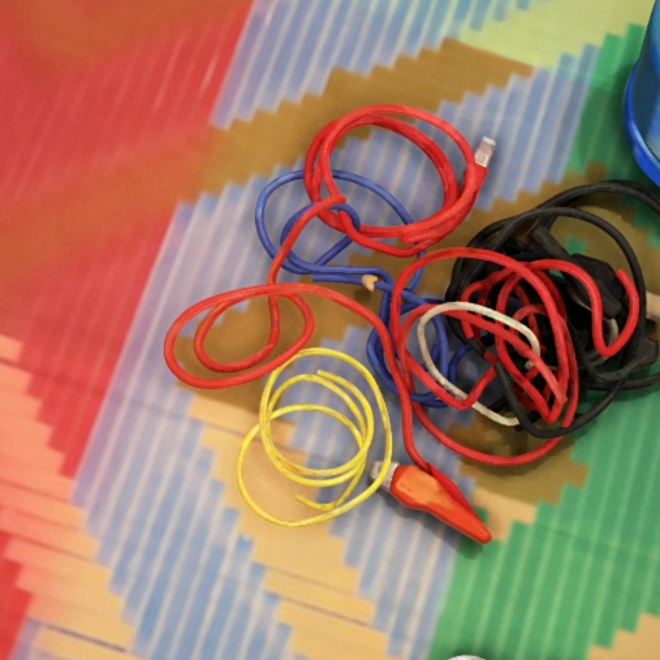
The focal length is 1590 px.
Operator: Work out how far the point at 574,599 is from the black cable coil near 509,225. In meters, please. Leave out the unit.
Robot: 0.165
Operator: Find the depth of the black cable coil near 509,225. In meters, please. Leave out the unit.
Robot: 0.704
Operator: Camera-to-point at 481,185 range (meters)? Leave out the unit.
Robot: 0.726
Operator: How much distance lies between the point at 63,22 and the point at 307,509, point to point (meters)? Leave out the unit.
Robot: 0.266
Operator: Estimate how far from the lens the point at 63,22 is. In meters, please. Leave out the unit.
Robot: 0.766
